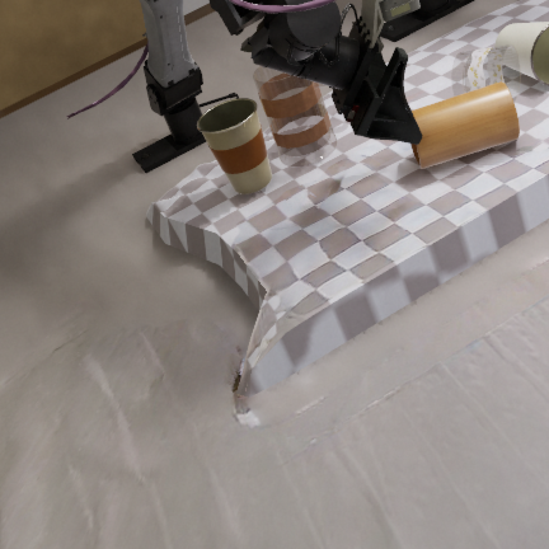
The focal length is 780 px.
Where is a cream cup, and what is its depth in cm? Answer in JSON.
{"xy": [548, 59], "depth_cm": 106.2}
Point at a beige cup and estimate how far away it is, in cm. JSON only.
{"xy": [228, 120], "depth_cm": 106.0}
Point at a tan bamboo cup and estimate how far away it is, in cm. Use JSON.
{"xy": [441, 135], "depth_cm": 91.9}
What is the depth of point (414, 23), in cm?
139.8
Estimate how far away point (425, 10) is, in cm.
140.2
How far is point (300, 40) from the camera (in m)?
0.76
